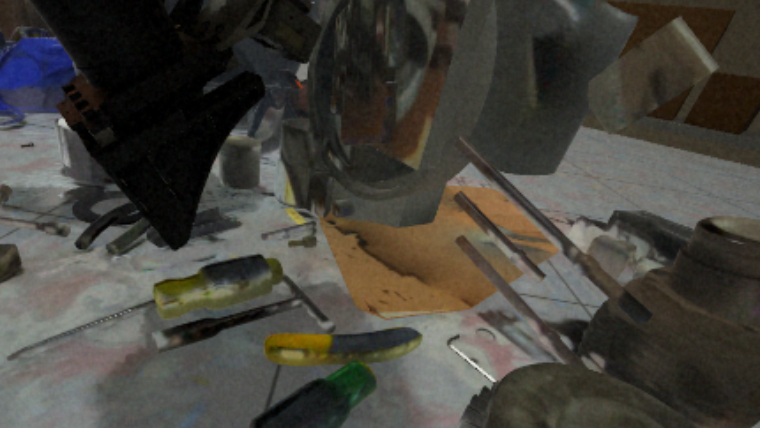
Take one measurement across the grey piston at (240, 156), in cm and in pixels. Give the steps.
Actual span ≈ 7.2 cm
Edges: (240, 136), (240, 189)
Apparent span = 189 - 136 = 53 px
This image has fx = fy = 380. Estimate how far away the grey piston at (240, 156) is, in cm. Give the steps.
Depth = focal length * actual span / apparent span = 380 * 7.2 / 53 = 51.6 cm
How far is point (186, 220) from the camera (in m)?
0.257
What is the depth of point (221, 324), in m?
0.294
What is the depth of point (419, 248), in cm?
46.4
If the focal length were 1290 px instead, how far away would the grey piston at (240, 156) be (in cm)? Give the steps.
Depth = focal length * actual span / apparent span = 1290 * 7.2 / 53 = 175.2 cm
